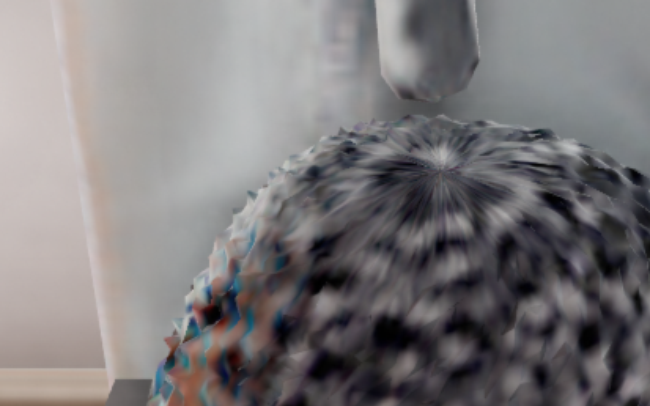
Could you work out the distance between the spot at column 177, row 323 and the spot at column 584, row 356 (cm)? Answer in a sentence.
Taking depth into account, the spot at column 177, row 323 and the spot at column 584, row 356 are 4.9 centimeters apart.

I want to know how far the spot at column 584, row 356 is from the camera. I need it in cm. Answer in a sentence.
The spot at column 584, row 356 lies at roughly 12.9 centimeters from the camera.

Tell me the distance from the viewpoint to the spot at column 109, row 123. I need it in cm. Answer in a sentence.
The spot at column 109, row 123 has a depth from the camera of 17.3 centimeters.

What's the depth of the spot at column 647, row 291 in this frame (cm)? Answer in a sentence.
Relative to the camera, the spot at column 647, row 291 sits at a depth of 13.1 centimeters.

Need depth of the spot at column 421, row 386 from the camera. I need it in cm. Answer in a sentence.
Looking through the camera, the spot at column 421, row 386 is about 13.1 centimeters away.

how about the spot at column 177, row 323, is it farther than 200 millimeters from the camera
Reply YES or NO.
NO.

